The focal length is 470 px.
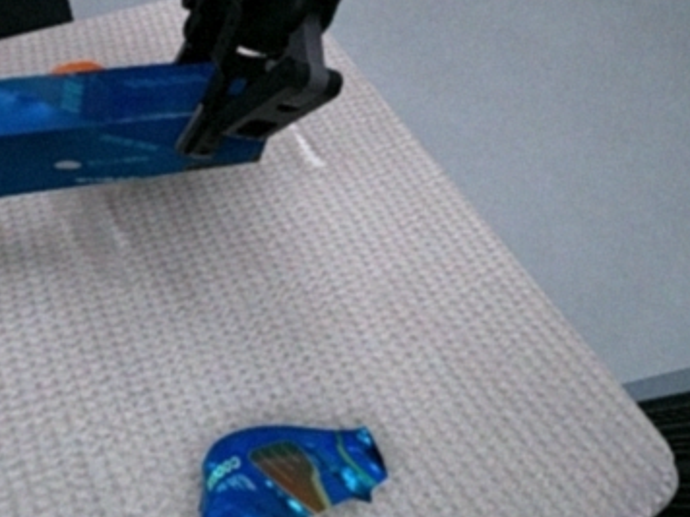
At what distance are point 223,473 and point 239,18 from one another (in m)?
0.237

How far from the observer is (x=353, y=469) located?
298 mm

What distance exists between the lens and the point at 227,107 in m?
0.200

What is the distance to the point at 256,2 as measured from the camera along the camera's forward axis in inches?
7.22

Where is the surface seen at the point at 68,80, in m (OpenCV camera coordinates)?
(-0.148, -0.094, 0.212)

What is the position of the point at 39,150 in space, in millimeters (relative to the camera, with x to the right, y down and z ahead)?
(-158, -55, 205)

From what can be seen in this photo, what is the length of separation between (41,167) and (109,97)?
5.3cm

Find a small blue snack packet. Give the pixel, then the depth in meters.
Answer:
[340, 465], 0.292 meters

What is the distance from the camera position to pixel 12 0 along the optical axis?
433 mm

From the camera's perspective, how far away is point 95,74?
21.9 centimetres

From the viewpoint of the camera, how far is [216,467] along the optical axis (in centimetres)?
26.8

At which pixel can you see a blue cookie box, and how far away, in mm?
[68,142], 208 mm

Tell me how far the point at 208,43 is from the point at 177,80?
2.7 centimetres

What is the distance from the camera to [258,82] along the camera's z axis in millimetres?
183

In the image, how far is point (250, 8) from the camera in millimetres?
184
